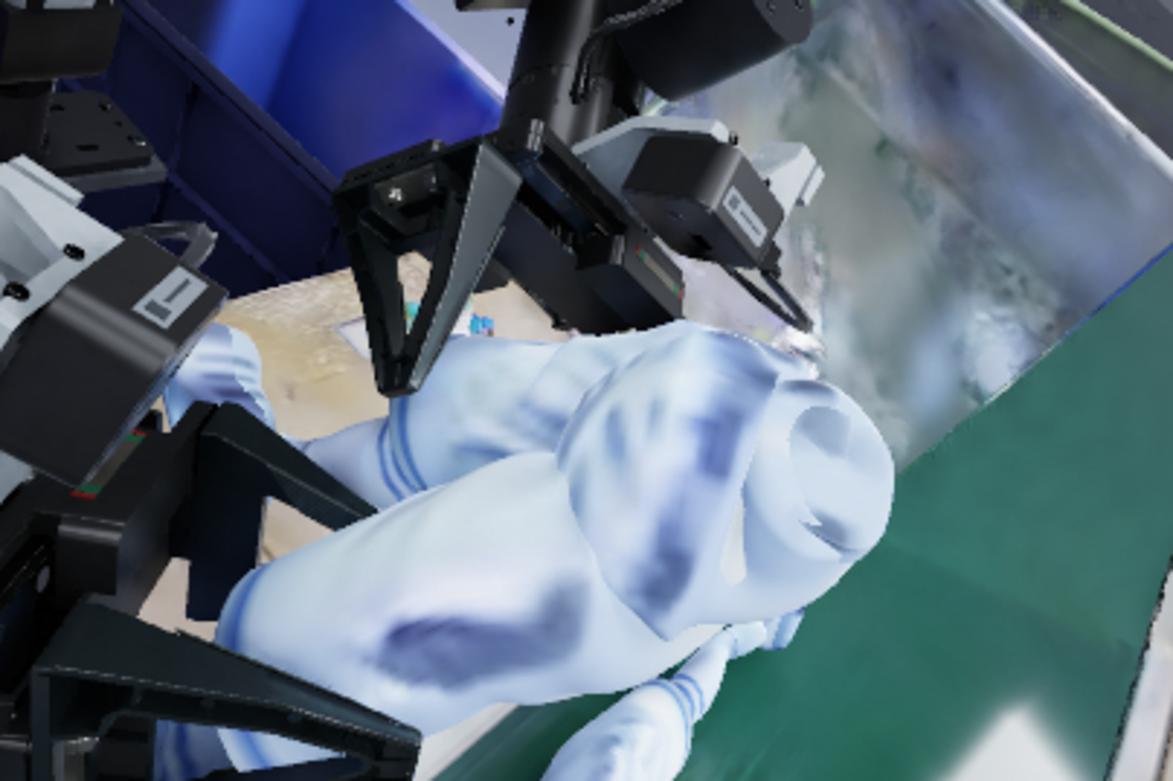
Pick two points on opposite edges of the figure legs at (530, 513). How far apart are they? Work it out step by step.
True size ≈ 17.4 cm
Endpoints: (235, 584), (876, 431)
Size in the image = √((876 − 235)² + (584 − 431)²) = 659 px
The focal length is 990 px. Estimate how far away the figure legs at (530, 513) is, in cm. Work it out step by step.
Distance = focal length × true size ÷ size in the image = 990 × 17.4 ÷ 659 = 26.1 cm
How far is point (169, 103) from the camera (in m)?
1.060
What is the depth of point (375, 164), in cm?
33.1
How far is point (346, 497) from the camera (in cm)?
29.1
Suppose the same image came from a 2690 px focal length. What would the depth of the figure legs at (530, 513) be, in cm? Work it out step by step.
Distance = focal length × true size ÷ size in the image = 2690 × 17.4 ÷ 659 = 71.0 cm
